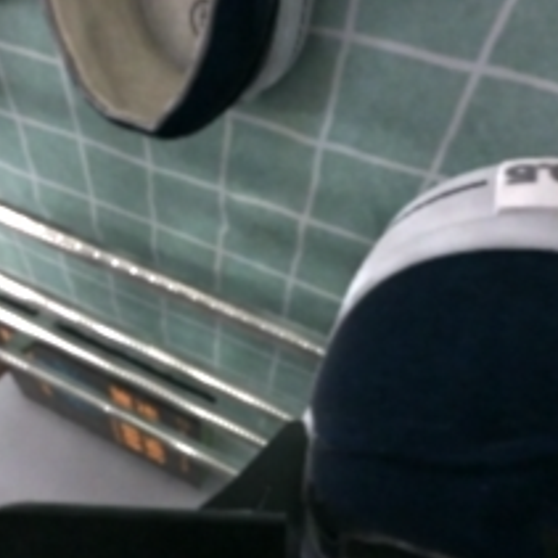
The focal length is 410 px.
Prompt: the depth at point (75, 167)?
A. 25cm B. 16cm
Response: A. 25cm

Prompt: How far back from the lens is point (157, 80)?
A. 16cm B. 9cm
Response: A. 16cm

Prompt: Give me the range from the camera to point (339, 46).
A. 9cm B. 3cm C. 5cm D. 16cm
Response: D. 16cm

